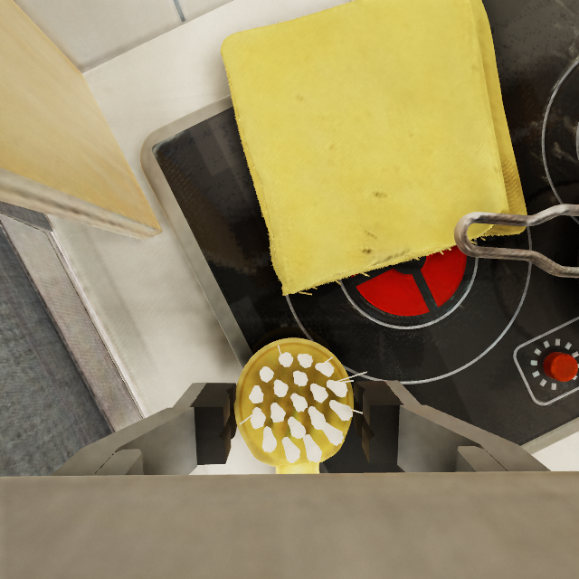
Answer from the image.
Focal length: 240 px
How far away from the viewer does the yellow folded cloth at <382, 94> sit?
93 millimetres
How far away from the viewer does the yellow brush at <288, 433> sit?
81 millimetres
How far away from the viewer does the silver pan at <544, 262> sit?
72 millimetres
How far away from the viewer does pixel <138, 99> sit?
102 millimetres
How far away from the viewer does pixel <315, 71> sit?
92 millimetres
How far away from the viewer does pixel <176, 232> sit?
100 millimetres
